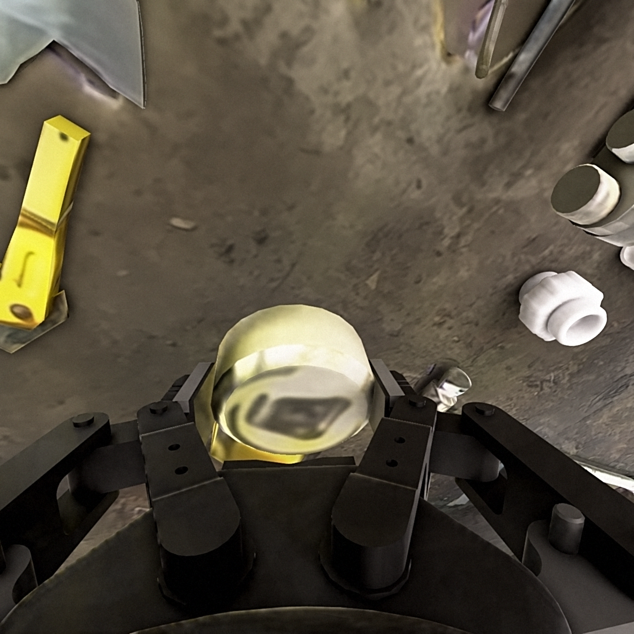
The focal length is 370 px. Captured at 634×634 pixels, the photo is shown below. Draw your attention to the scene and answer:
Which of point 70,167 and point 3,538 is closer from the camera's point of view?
point 3,538

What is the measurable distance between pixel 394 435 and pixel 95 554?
0.061 meters

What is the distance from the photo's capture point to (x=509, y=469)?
0.088 metres

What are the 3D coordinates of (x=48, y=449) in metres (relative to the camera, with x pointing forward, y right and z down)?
(0.088, -0.064, 0.032)

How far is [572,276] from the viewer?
1.086ft

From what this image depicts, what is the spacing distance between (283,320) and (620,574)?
102mm

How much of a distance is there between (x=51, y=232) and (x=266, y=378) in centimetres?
22.6

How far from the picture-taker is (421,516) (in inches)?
2.72

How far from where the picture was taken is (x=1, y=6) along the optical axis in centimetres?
18.4

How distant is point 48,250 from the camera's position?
260 mm

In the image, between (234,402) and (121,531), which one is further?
(234,402)

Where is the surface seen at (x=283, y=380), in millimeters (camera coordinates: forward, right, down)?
(123, -11, 21)

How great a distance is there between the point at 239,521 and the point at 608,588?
6.3 centimetres

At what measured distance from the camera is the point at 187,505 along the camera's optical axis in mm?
60

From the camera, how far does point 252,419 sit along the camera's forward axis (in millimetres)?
134

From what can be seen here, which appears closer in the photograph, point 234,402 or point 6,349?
point 234,402

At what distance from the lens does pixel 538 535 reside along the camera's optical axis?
0.239 ft

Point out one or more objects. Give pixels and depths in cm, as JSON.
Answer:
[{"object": "short yellowish cylinder", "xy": [273, 410], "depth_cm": 13.2}, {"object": "thin bent tube", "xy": [497, 16], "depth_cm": 17.1}, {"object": "yellow pipe cutter", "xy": [30, 240], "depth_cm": 25.5}, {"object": "white union fitting", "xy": [567, 293], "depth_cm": 32.0}]
